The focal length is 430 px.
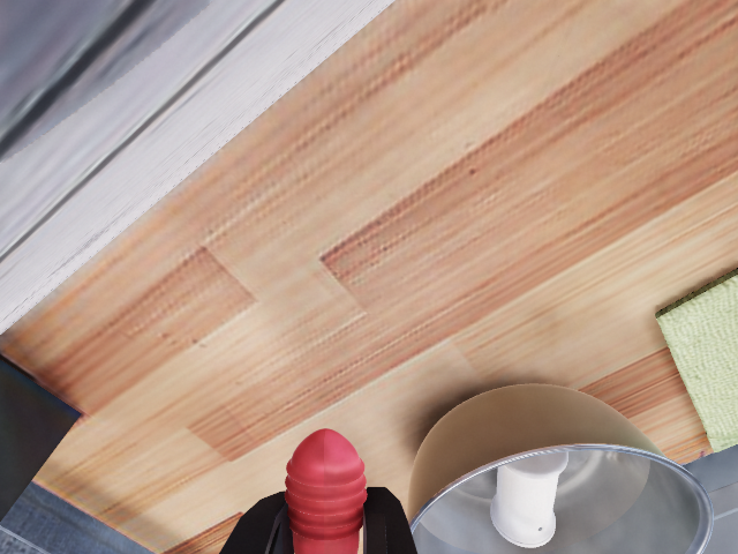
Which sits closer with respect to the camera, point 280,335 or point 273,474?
point 280,335

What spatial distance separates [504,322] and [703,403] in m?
0.102

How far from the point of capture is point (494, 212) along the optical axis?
154 mm

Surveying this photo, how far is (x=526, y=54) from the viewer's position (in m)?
0.130

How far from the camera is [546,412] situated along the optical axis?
0.525ft

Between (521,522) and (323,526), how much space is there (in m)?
0.109

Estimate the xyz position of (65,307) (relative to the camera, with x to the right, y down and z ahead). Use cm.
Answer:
(-12.0, 1.2, 17.1)

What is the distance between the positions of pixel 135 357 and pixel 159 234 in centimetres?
6.0

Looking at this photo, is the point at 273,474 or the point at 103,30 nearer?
the point at 103,30

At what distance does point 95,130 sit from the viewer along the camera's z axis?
18mm

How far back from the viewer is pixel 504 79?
0.438 ft

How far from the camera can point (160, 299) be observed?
0.556ft

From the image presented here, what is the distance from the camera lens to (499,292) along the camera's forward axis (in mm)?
170

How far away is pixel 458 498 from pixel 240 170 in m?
0.194

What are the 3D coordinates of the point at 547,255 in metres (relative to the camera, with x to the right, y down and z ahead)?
(0.067, -0.008, 0.162)

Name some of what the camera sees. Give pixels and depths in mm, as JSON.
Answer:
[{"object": "fork", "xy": [333, 487], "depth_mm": 126}]

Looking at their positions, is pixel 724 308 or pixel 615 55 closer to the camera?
pixel 615 55

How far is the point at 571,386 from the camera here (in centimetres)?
19.3
